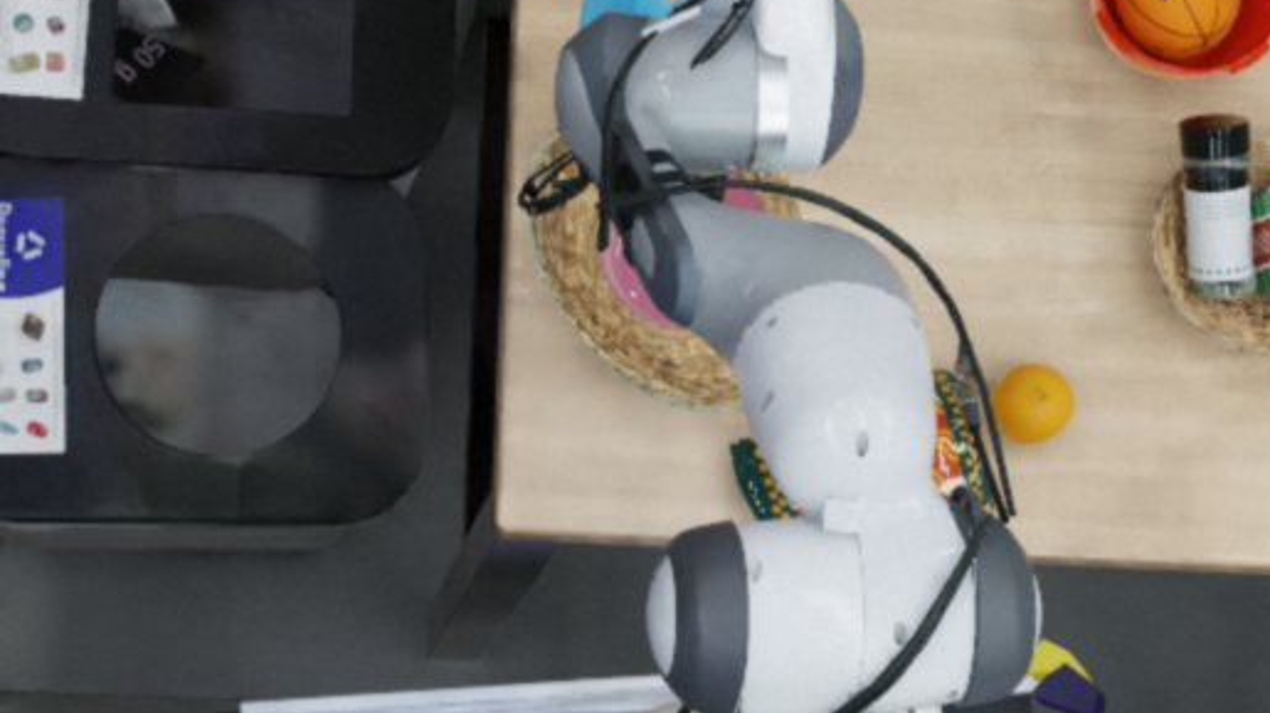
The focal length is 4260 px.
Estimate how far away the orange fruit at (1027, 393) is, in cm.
292.9
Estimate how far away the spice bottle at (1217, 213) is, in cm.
302.5
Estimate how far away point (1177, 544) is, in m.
2.984
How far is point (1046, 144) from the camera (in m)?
3.017
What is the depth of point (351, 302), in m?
3.392
